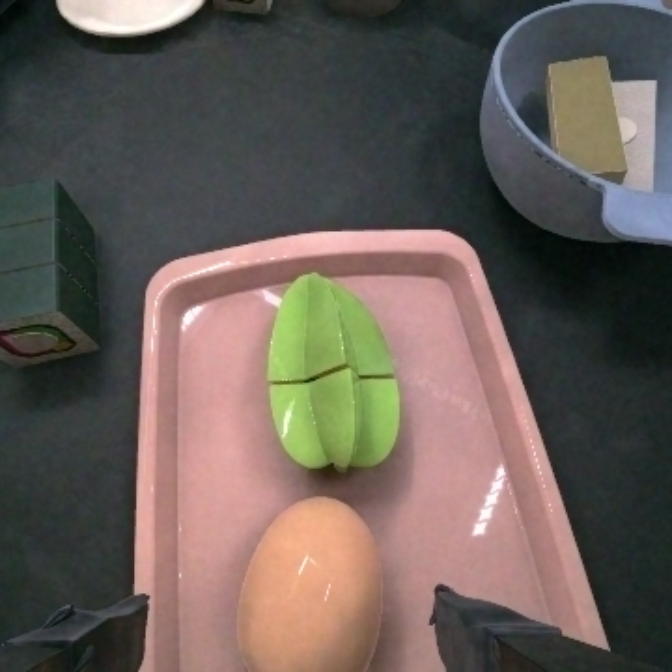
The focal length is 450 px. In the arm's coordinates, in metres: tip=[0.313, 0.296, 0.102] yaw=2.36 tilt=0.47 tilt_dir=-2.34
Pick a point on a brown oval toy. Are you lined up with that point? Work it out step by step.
Brown oval toy: at (299, 583)
Spot straight below the gripper: (294, 590)
Error right in the picture: about 0.002 m
Error up in the picture: about 0.002 m
Picture right, in the arm's axes = (cos(yaw), sin(yaw)) = (cos(2.36), sin(2.36)) = (-0.710, 0.704)
Picture up, in the arm's axes = (-sin(yaw), cos(yaw)) = (-0.704, -0.710)
Move = error right * picture right + error up * picture up = 0.002 * (-0.710, 0.704) + 0.002 * (-0.704, -0.710) = (-0.003, 0.000) m
New position = tip + move = (0.313, 0.296) + (-0.003, 0.000) = (0.310, 0.296) m
Length of the move = sqrt((-0.003)^2 + 0.000^2) = 0.003 m
Lined up (within 0.02 m)? 0.003 < 0.02, so yes
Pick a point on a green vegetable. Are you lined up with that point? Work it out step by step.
Green vegetable: at (318, 350)
Spot straight below the gripper: (294, 590)
Error right in the picture: about 0.007 m
Error up in the picture: about 0.073 m
Picture right, in the arm's axes = (cos(yaw), sin(yaw)) = (cos(2.36), sin(2.36)) = (-0.710, 0.704)
Picture up, in the arm's axes = (-sin(yaw), cos(yaw)) = (-0.704, -0.710)
Move = error right * picture right + error up * picture up = 0.007 * (-0.710, 0.704) + 0.073 * (-0.704, -0.710) = (-0.056, -0.047) m
New position = tip + move = (0.313, 0.296) + (-0.056, -0.047) = (0.257, 0.249) m
Length of the move = sqrt((-0.056)^2 + (-0.047)^2) = 0.073 m
Lined up (within 0.02 m)? 0.073 >= 0.02, so no
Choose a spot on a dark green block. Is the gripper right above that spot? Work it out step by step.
Dark green block: at (38, 310)
Spot straight below the gripper: (294, 590)
Error right in the picture: about -0.096 m
Error up in the picture: about 0.088 m
Picture right, in the arm's axes = (cos(yaw), sin(yaw)) = (cos(2.36), sin(2.36)) = (-0.710, 0.704)
Picture up, in the arm's axes = (-sin(yaw), cos(yaw)) = (-0.704, -0.710)
Move = error right * picture right + error up * picture up = -0.096 * (-0.710, 0.704) + 0.088 * (-0.704, -0.710) = (0.006, -0.130) m
New position = tip + move = (0.313, 0.296) + (0.006, -0.130) = (0.319, 0.166) m
Length of the move = sqrt(0.006^2 + (-0.130)^2) = 0.130 m
Lined up (within 0.02 m)? 0.130 >= 0.02, so no
